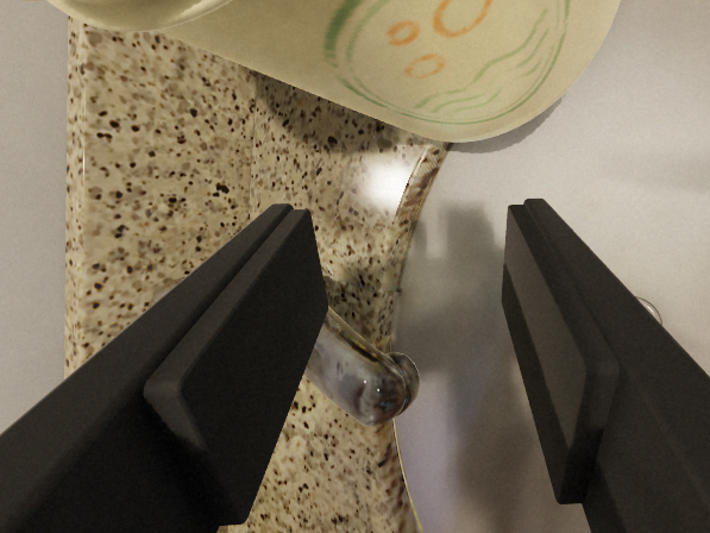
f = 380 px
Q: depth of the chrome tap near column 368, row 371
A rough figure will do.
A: Its depth is about 0.16 meters.
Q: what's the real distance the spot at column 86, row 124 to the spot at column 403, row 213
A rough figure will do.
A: Just about 0.18 meters.
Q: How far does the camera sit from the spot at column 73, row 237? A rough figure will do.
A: About 0.27 meters.
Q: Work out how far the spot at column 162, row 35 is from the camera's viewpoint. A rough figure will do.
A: 0.27 meters.
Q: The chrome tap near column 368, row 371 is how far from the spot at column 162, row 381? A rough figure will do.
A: Looks like 0.13 meters.
